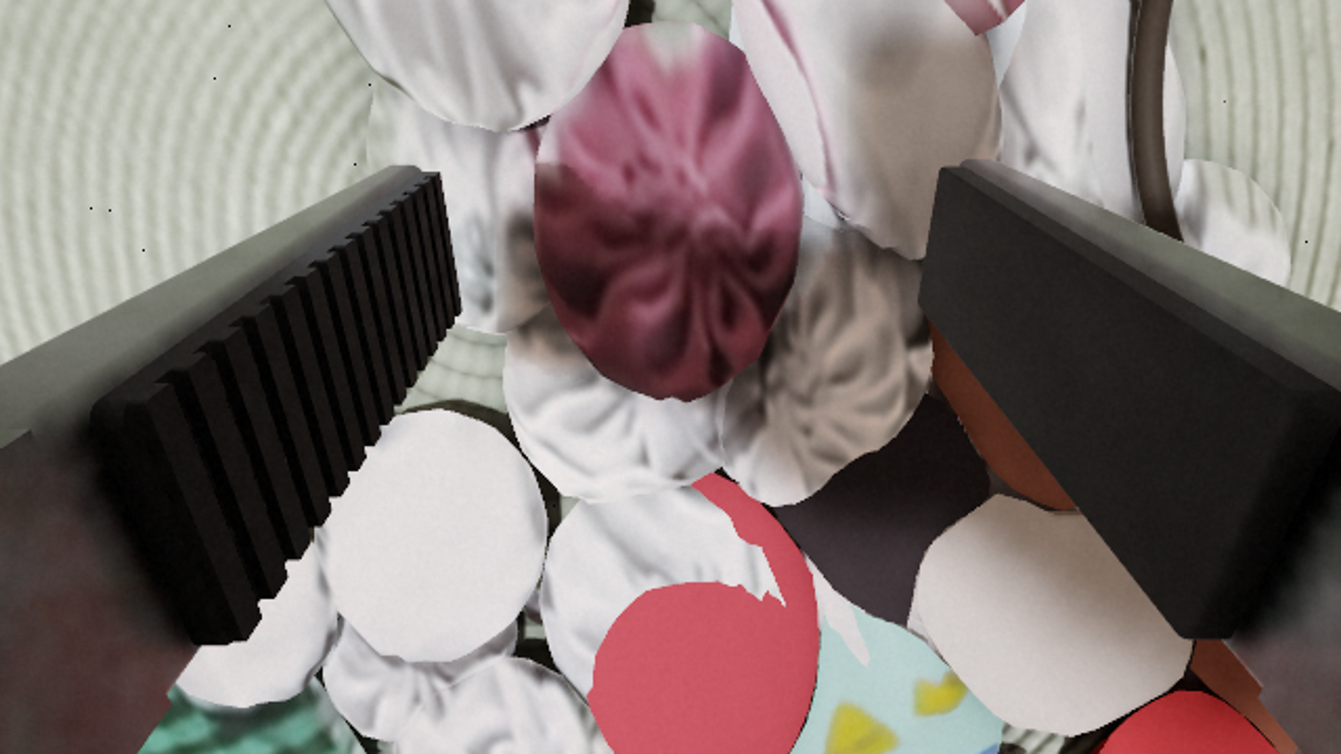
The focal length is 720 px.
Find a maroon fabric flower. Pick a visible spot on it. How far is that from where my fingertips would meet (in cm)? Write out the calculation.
Where the fingertips would meet: at (688, 222), depth ≈ 10.9 cm
Maroon fabric flower: at (694, 210), depth ≈ 13.7 cm
Ahead = object depth - fingertip depth = 13.7 - 10.9 = 2.8 cm
Right of the fingertips ≈ 0.2 cm
Down from the fingertips ≈ -0.9 cm
Distance = √(ahead² + right² + down²) = √(2.8² + 0.2² + (-0.9)²) = 2.9 cm
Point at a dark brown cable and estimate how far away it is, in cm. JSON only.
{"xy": [1149, 158], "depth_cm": 13.8}
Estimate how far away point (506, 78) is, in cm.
13.4
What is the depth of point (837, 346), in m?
0.15
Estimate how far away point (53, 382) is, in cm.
4.2
